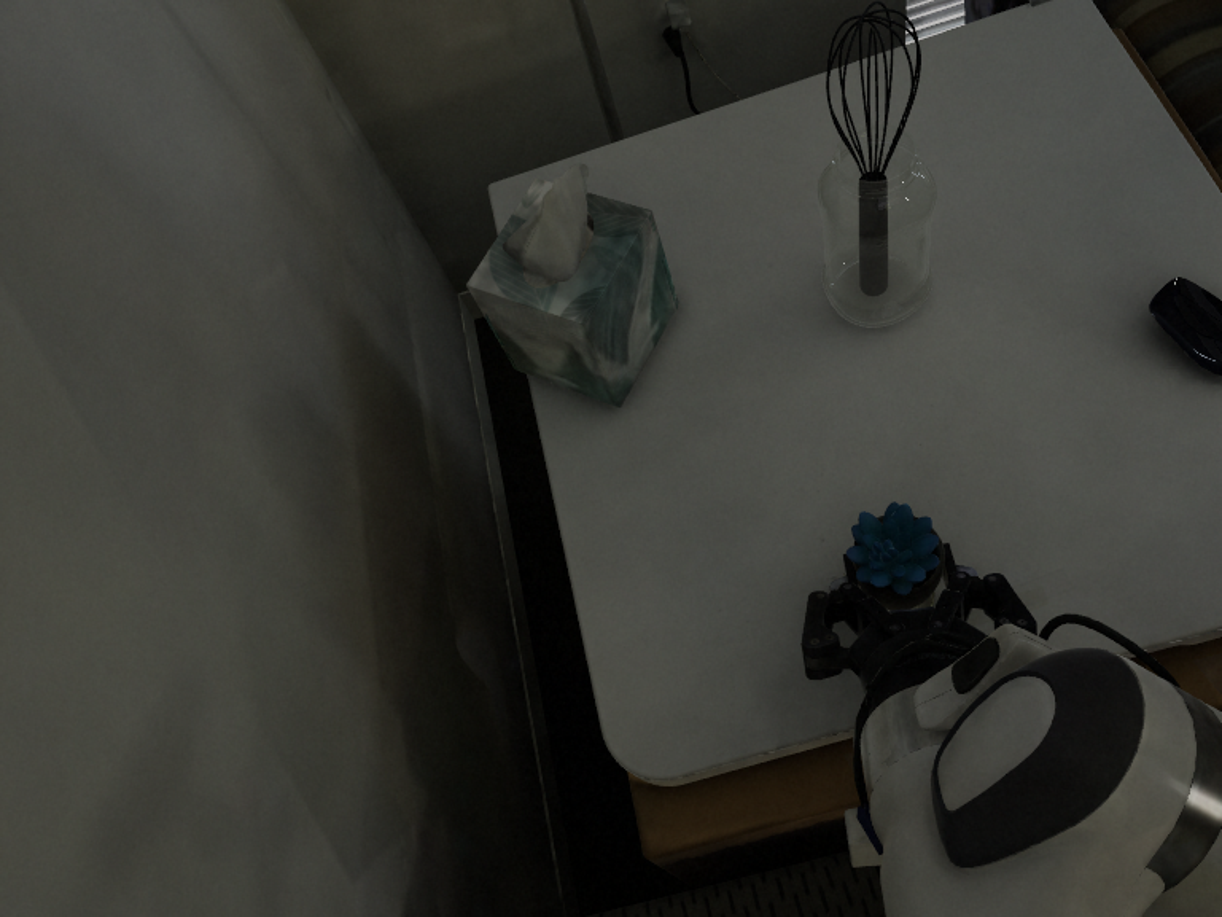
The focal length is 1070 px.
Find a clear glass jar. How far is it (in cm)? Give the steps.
Pixel: (877, 253)
Edges: (822, 232), (930, 226)
Apparent size = √((930 − 822)² + (232 − 226)²) = 108 px
Real size ≈ 8.0 cm
Distance from the camera = focal length × real size ÷ apparent size = 1070 × 8.0 ÷ 108 = 79.3 cm
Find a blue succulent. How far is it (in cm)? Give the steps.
Pixel: (891, 553)
Edges: (856, 572), (940, 538)
Apparent size = √((940 − 856)² + (572 − 538)²) = 91 px
Real size ≈ 5.8 cm
Distance from the camera = focal length × real size ÷ apparent size = 1070 × 5.8 ÷ 91 = 68.2 cm
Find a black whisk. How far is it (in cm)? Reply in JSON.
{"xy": [875, 177], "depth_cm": 78.3}
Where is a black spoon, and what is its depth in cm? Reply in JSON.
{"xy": [1181, 306], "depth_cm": 81.4}
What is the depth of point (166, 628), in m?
0.64
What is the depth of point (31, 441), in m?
0.56
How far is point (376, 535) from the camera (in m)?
1.05
